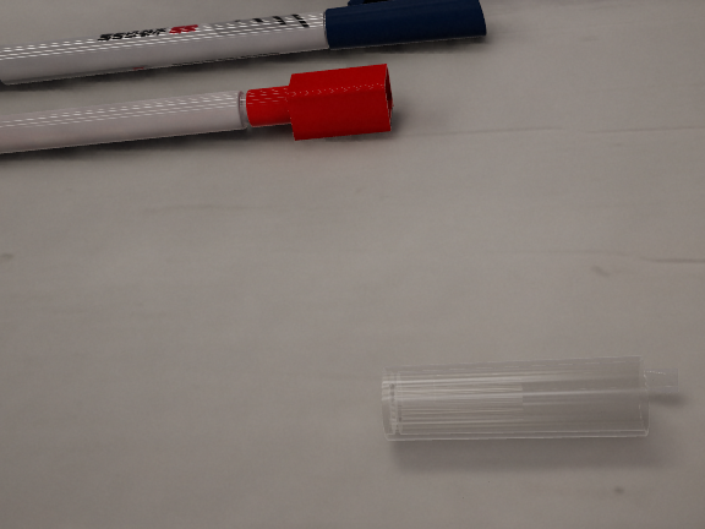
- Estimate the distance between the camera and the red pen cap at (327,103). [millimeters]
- about 249 millimetres
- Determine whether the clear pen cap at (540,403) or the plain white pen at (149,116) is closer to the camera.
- the clear pen cap
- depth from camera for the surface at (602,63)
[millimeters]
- about 269 millimetres
